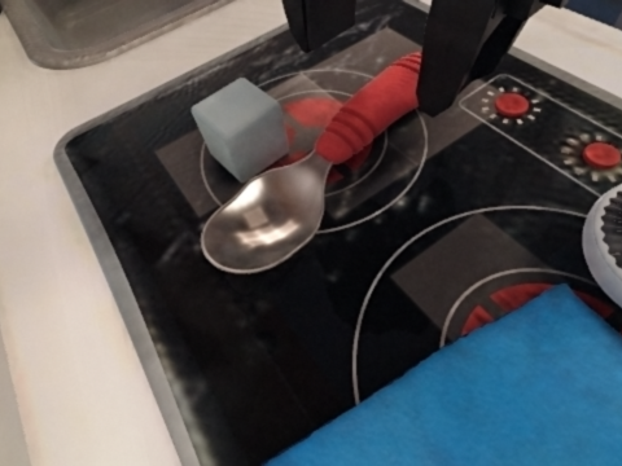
**Question:** Estimate how far from the lens the spoon at (241, 229) is. Roughly is fine. Answer in a sentence.
**Answer:** The camera is 13 centimetres from the spoon at (241, 229).

**Question:** Estimate how far from the lens the cube at (252, 146) is. Roughly is fine. Answer in a sentence.
**Answer:** The camera is 14 centimetres from the cube at (252, 146).

**Question:** Estimate how far from the lens the point at (210, 188) is. Roughly is fine. Answer in a sentence.
**Answer:** The camera is 15 centimetres from the point at (210, 188).

**Question:** Estimate how far from the lens the point at (289, 197) is. Roughly is fine. Answer in a sentence.
**Answer:** The camera is 14 centimetres from the point at (289, 197).

**Question:** Estimate how far from the lens the point at (312, 322) is. Roughly is fine. Answer in a sentence.
**Answer:** The camera is 12 centimetres from the point at (312, 322).

**Question:** Estimate how far from the lens the point at (333, 202) is. Roughly is fine. Answer in a sentence.
**Answer:** The camera is 14 centimetres from the point at (333, 202).

